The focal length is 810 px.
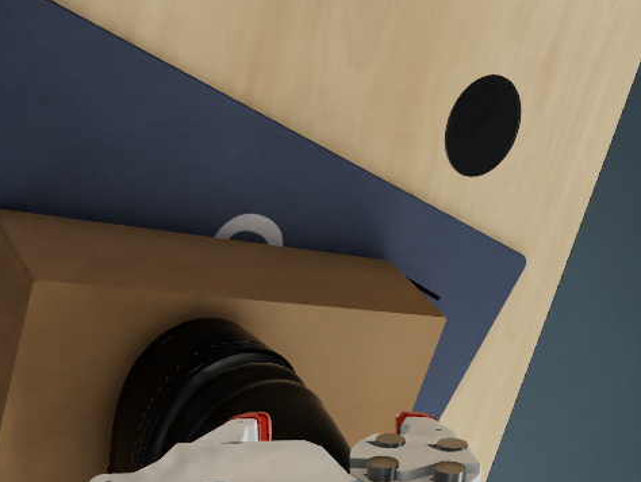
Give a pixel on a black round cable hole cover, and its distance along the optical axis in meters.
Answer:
(469, 133), 0.434 meters

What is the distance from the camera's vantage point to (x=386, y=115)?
398 mm

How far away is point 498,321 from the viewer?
1.671 ft

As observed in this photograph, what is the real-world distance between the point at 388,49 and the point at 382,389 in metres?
0.161

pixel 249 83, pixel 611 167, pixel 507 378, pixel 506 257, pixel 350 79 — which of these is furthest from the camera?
pixel 611 167

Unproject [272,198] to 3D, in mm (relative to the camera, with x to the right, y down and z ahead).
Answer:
(-22, -20, 373)

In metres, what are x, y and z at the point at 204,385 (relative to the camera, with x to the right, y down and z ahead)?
(-0.039, 0.049, 0.271)

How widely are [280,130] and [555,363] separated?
1.717 metres

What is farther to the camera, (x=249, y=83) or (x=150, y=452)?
(x=249, y=83)

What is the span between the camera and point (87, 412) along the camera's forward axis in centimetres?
29.4

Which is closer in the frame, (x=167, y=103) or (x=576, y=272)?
(x=167, y=103)

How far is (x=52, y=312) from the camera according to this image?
10.72 inches

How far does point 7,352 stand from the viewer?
10.85 inches

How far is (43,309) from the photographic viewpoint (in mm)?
270

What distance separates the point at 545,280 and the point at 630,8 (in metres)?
0.171

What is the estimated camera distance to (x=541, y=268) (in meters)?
0.515

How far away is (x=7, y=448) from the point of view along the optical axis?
281 mm

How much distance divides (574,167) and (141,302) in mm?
309
